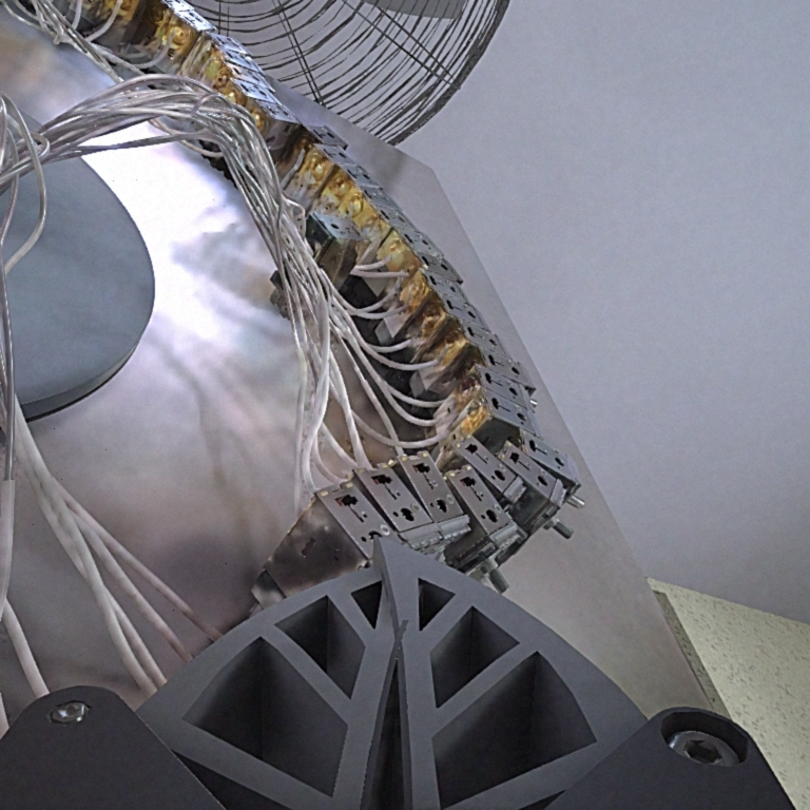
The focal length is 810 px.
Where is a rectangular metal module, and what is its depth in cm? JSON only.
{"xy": [424, 342], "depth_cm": 50.3}
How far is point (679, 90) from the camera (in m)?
1.47
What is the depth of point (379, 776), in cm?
6.9
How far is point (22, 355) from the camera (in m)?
0.34
